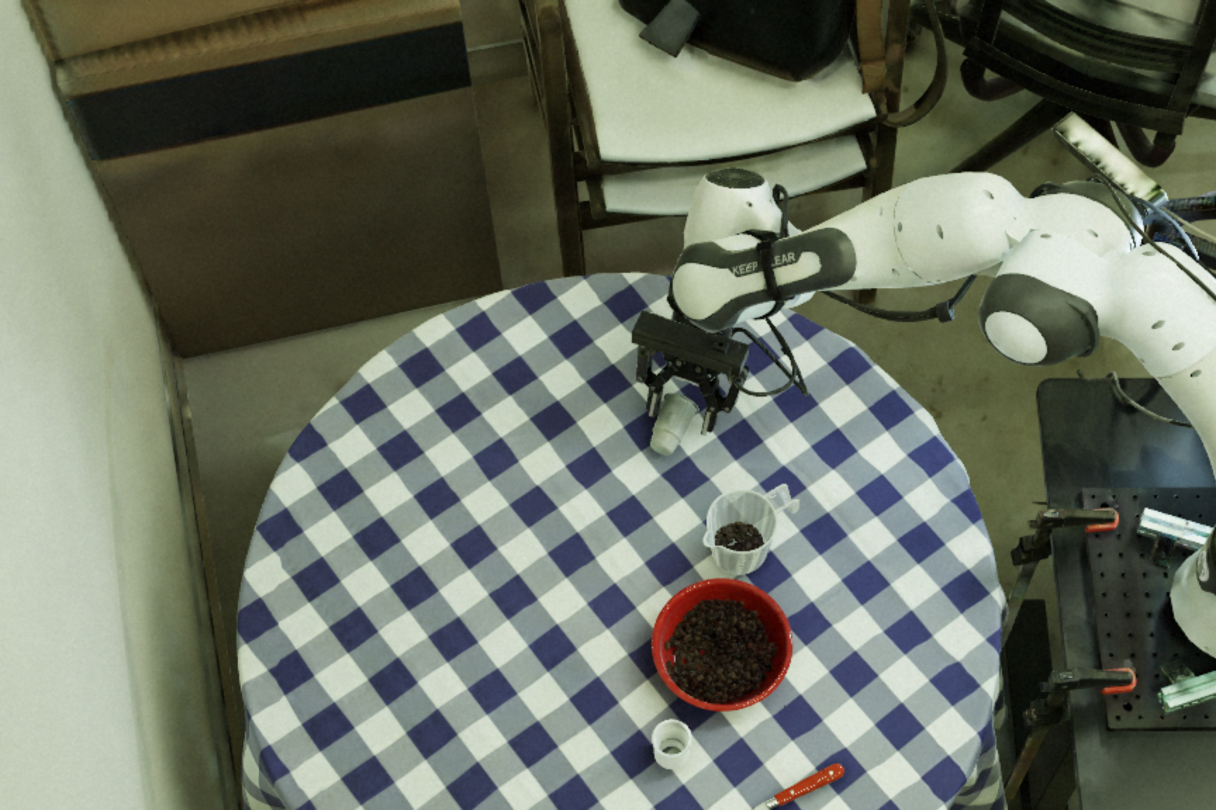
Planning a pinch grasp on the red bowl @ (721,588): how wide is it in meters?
0.16
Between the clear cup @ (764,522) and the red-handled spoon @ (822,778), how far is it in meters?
0.32
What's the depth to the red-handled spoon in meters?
2.30
